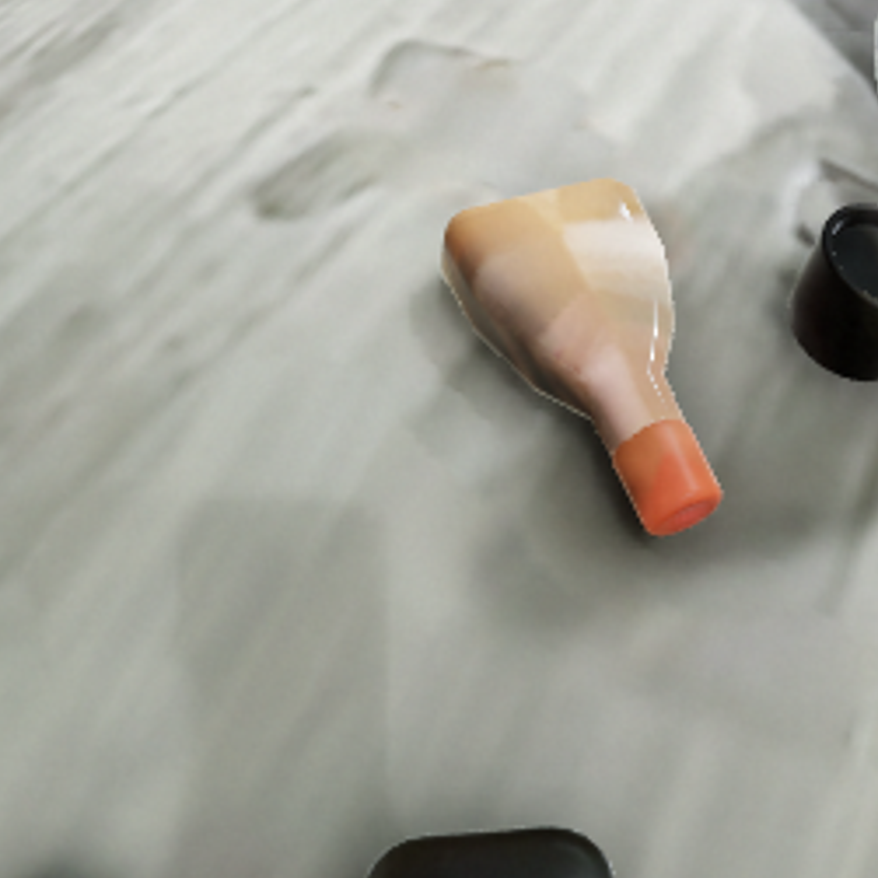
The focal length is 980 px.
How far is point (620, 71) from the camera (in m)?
0.20
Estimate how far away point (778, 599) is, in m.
0.13
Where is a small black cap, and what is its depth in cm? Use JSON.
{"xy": [837, 295], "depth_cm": 14.3}
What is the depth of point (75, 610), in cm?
13.3
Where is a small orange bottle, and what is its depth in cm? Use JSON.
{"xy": [508, 260], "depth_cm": 14.7}
